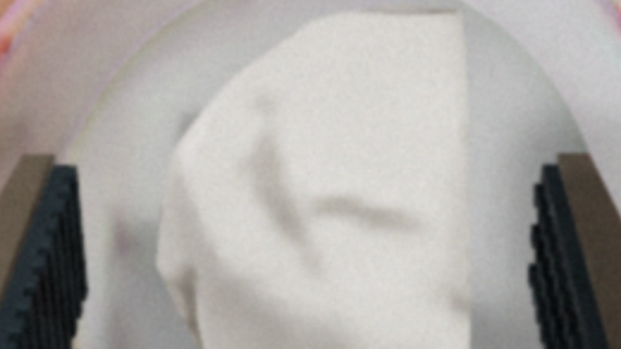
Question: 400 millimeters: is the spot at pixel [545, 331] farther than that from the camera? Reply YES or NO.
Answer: NO.

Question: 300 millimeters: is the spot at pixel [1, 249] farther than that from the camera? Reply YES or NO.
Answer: NO.

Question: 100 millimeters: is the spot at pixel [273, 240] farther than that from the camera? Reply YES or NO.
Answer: YES.

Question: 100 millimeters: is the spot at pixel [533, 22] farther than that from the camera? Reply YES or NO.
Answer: YES.

